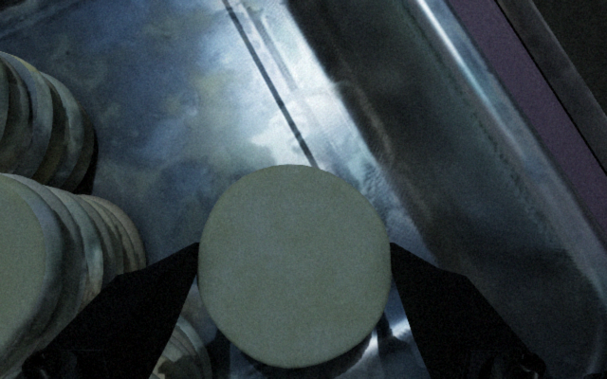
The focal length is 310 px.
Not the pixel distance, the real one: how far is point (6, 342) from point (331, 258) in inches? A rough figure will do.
approx 4 inches
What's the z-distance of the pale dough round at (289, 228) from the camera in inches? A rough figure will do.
The camera is 5 inches from the pale dough round at (289, 228).
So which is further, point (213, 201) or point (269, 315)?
I think point (213, 201).
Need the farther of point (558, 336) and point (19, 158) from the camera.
Point (19, 158) is further.
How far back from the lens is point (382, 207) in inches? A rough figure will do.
Estimated at 7 inches.
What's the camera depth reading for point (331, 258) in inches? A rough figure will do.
I'd say 5 inches.
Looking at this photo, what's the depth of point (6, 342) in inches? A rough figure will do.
Looks like 4 inches.
